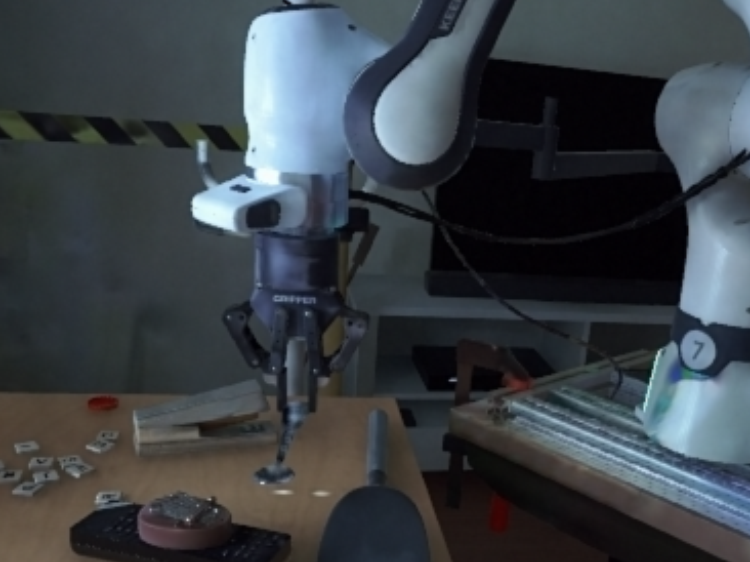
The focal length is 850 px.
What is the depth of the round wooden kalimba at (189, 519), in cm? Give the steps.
Real span ≈ 6.7 cm
Opposite edges: (137, 519), (231, 519)
Span in the image = 231 - 137 = 94 px
Distance = focal length × real span / span in the image = 850 × 6.7 / 94 = 60.6 cm
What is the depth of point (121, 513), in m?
0.67
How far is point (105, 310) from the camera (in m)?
2.44
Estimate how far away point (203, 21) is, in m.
2.25
